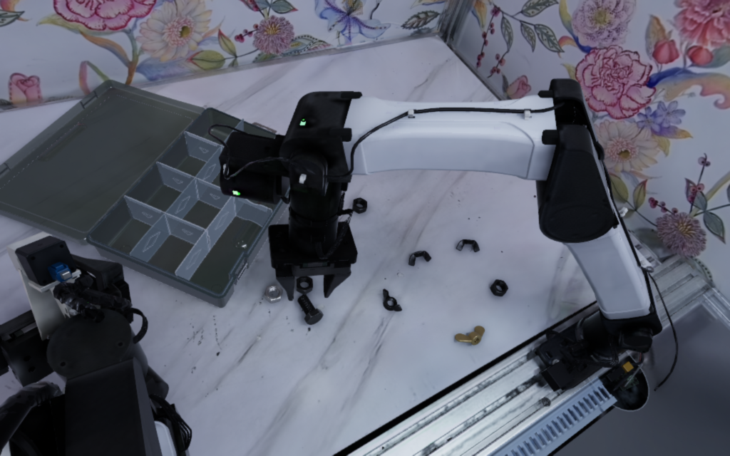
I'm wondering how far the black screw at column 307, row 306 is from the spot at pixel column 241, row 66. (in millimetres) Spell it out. five hundred seventy-two millimetres
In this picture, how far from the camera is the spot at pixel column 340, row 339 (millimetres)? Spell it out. six hundred twenty-nine millimetres
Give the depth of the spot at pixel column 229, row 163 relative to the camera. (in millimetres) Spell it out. four hundred sixty-nine millimetres
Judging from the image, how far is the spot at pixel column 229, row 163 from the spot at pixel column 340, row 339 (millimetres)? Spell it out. two hundred ninety-two millimetres
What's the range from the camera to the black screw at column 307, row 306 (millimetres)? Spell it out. six hundred twenty-eight millimetres
